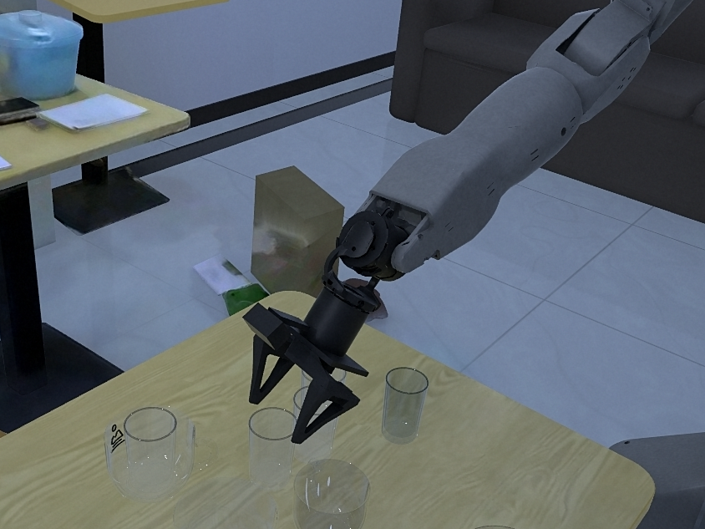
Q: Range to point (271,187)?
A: ~2600 mm.
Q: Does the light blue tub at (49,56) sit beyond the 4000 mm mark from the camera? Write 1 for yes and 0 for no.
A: 0
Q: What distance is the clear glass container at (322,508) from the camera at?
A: ~920 mm.
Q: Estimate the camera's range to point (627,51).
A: ~1052 mm.
